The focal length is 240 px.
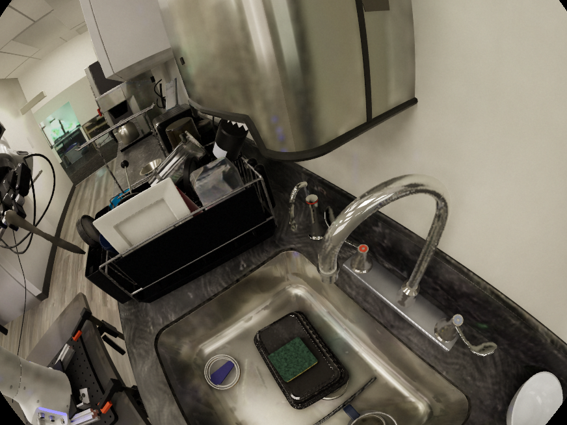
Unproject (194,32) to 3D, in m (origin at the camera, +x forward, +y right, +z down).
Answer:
(0.156, -0.081, -0.160)

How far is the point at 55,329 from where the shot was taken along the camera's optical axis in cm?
44.2

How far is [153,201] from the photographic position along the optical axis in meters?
0.381

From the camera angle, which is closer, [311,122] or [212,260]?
[311,122]

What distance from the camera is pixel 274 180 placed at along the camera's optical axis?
71.1 centimetres

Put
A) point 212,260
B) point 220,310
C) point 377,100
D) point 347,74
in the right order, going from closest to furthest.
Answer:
point 347,74 < point 377,100 < point 220,310 < point 212,260

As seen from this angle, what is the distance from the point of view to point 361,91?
174mm

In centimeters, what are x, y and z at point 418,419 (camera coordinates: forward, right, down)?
(29.5, 27.7, 43.4)

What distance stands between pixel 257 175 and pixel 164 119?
767mm

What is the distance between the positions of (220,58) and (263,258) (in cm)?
43.1

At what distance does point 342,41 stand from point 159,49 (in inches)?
16.73

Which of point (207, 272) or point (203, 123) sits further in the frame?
point (203, 123)

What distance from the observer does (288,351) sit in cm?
41.9

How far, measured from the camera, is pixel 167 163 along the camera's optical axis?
53.4cm

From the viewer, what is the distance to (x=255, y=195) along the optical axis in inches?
18.48

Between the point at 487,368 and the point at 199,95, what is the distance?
1.976 feet

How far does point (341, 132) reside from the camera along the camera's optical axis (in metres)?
0.184
